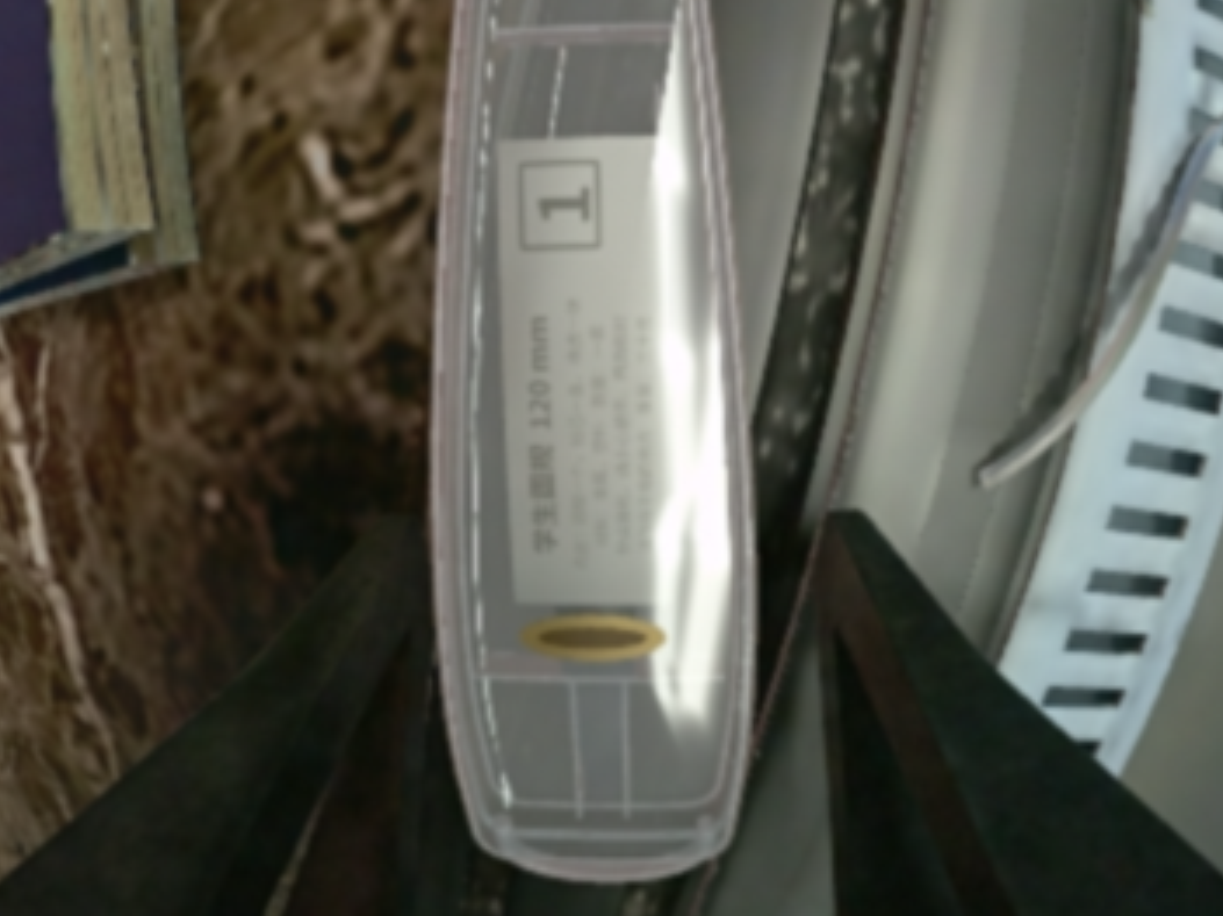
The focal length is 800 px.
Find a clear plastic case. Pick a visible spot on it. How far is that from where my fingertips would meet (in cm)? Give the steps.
Where the fingertips would meet: pixel (622, 561), depth ~ 10.2 cm
Clear plastic case: pixel (649, 761), depth ~ 9.9 cm
Forward = object depth - fingertip depth = 9.9 - 10.2 = -0.3 cm
Right of the fingertips ~ 0.4 cm
Down from the fingertips ~ 2.9 cm
Distance = sqrt(forward**2 + right**2 + down**2) = sqrt((-0.3)**2 + 0.4**2 + 2.9**2) = 2.9 cm
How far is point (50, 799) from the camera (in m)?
0.126
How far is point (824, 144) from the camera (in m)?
0.109
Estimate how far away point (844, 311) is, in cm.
10.9
